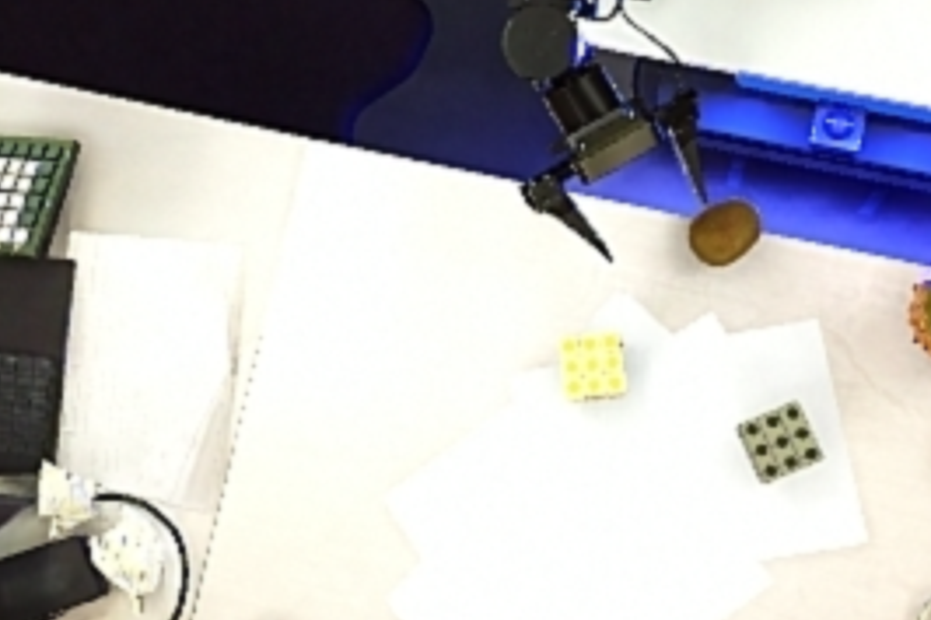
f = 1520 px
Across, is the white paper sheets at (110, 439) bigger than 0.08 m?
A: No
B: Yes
B

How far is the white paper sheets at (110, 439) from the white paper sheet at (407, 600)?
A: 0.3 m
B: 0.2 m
A

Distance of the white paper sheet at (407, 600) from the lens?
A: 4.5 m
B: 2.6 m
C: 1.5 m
C

